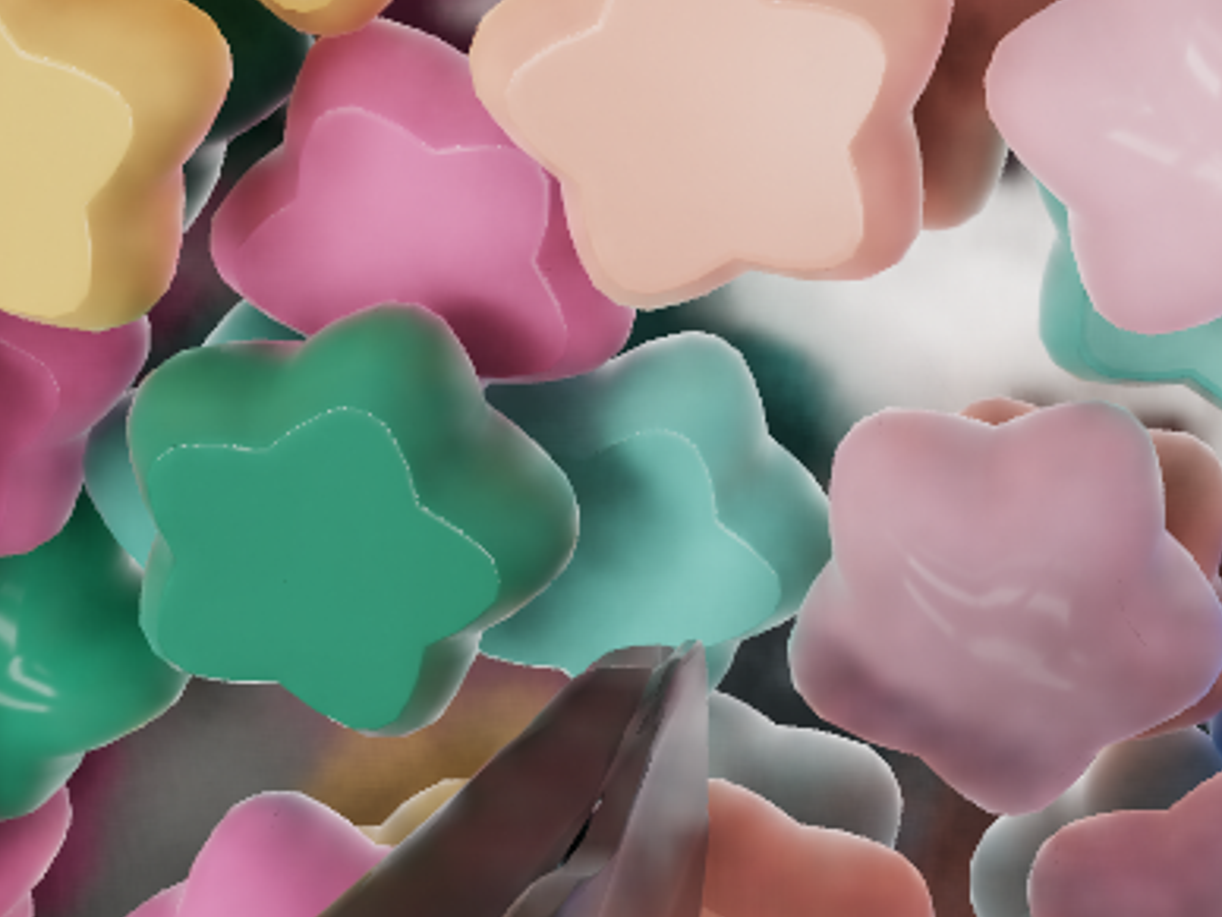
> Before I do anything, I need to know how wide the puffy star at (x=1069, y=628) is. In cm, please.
The puffy star at (x=1069, y=628) measures 2.2 cm across.
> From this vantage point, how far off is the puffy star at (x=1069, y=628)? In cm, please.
The puffy star at (x=1069, y=628) has a depth from the camera of 14.7 cm.
